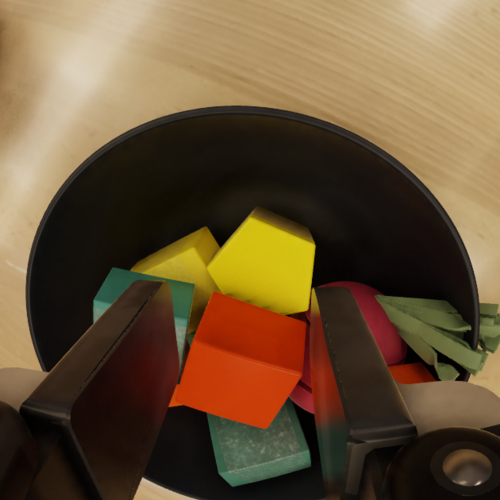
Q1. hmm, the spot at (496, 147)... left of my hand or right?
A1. Right

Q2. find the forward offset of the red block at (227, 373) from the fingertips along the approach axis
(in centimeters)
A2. Around 3.5 cm

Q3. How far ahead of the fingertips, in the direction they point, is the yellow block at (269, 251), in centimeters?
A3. Around 6.5 cm

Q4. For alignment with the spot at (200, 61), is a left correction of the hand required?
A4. Yes

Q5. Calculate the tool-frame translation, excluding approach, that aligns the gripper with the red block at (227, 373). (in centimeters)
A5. Left by 0.9 cm, down by 3.8 cm

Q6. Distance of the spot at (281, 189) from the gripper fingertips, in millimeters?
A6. Around 102 mm

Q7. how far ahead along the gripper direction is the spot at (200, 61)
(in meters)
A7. Around 0.113 m

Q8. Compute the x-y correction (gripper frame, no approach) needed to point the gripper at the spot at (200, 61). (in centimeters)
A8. Left by 3.0 cm, up by 7.0 cm

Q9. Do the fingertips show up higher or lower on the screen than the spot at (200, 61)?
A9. Lower

